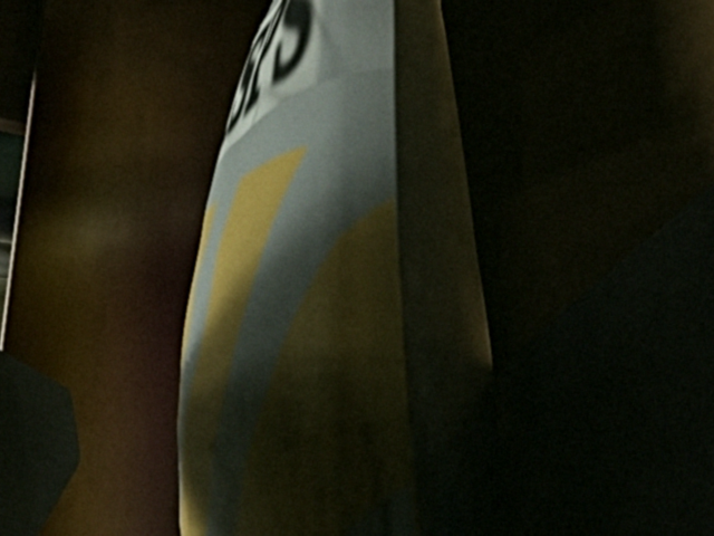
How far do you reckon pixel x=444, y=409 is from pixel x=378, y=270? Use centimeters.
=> 1.4 cm.
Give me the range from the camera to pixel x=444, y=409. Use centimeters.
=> 5.9 cm.
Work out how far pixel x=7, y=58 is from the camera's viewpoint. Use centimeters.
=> 18.0 cm.
